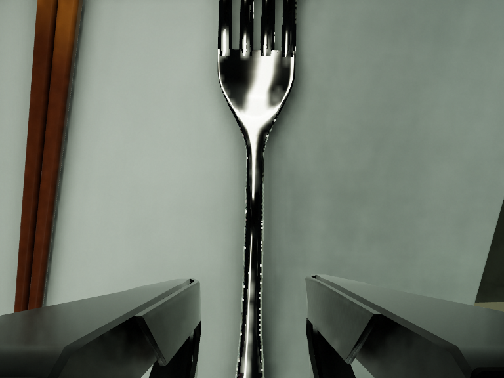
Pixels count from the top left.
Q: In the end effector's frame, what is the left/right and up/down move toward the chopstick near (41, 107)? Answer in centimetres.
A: Move the gripper 6.8 cm to the left and 4.1 cm up.
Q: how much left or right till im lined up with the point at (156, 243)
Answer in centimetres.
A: Approximately 3.5 cm to the left.
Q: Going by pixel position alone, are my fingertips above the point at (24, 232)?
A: No.
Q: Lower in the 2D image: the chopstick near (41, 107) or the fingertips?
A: In the 2D image, the fingertips appear lower than the chopstick near (41, 107).
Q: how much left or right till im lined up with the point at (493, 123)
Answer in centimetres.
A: Approximately 7.9 cm to the right.
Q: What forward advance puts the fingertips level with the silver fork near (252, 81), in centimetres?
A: 5.9 cm from the fingertips.
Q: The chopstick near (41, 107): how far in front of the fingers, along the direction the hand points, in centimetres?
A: Roughly 5.7 cm ahead of the tips.
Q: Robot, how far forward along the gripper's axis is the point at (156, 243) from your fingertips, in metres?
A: About 0.063 m, forward only.
